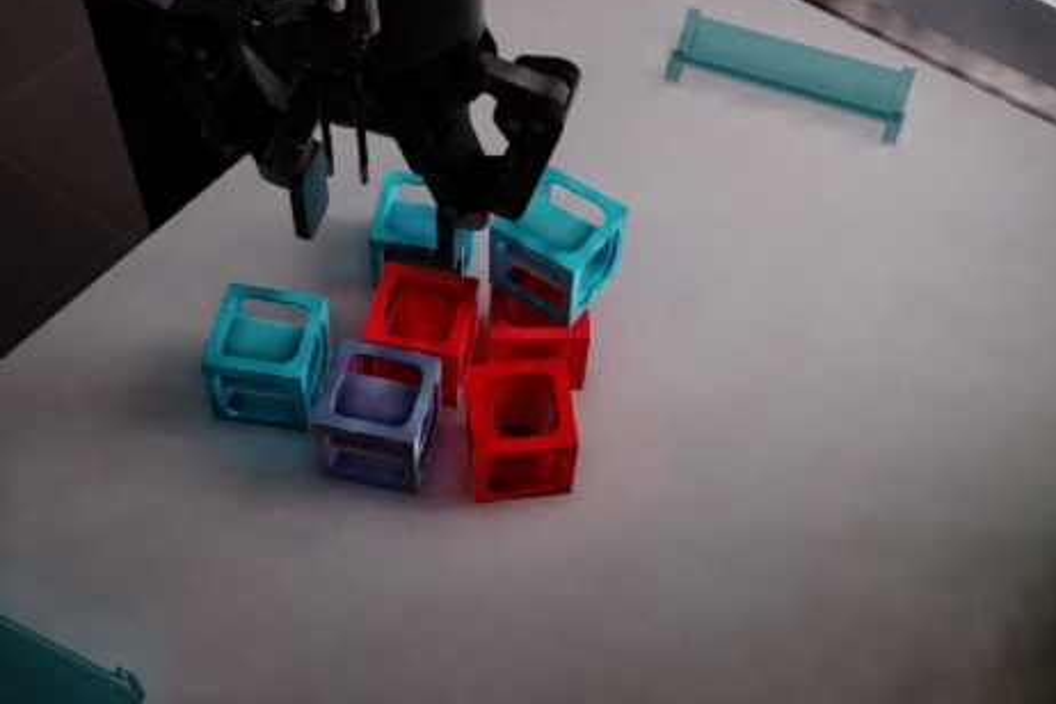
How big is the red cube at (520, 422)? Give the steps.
Real size ≈ 6.2 cm
Endpoints: (514, 363), (528, 498)
Apparent size = √((528 - 514)² + (498 - 363)²) = 136 px
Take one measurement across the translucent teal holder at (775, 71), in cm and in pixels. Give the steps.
Real size ≈ 13.5 cm
Endpoints: (679, 45), (903, 107)
Apparent size = √((903 - 679)² + (107 - 45)²) = 232 px
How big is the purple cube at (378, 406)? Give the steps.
Real size ≈ 6.3 cm
Endpoints: (362, 484), (391, 347)
Apparent size = √((391 - 362)² + (484 - 347)²) = 140 px
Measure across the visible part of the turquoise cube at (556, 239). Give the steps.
Real size ≈ 6.0 cm
Endpoints: (521, 301), (587, 187)
Apparent size = √((587 - 521)² + (301 - 187)²) = 132 px
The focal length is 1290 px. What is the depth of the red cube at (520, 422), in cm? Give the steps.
Distance = focal length × real size / apparent size = 1290 × 6.2 / 136 = 58.8 cm
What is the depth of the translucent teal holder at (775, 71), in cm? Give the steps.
Distance = focal length × real size / apparent size = 1290 × 13.5 / 232 = 75.1 cm
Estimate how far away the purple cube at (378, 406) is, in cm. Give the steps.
Distance = focal length × real size / apparent size = 1290 × 6.3 / 140 = 58.0 cm
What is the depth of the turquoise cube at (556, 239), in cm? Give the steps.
Distance = focal length × real size / apparent size = 1290 × 6.0 / 132 = 58.6 cm
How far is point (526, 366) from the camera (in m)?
0.571
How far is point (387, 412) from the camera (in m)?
0.559
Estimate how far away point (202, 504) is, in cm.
56.8
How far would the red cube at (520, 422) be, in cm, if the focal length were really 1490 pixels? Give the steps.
Distance = focal length × real size / apparent size = 1490 × 6.2 / 136 = 67.9 cm
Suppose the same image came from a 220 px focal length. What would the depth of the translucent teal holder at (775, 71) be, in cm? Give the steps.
Distance = focal length × real size / apparent size = 220 × 13.5 / 232 = 12.8 cm
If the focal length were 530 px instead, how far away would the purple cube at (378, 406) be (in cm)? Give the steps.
Distance = focal length × real size / apparent size = 530 × 6.3 / 140 = 23.9 cm
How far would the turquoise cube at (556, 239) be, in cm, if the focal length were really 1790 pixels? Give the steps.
Distance = focal length × real size / apparent size = 1790 × 6.0 / 132 = 81.4 cm
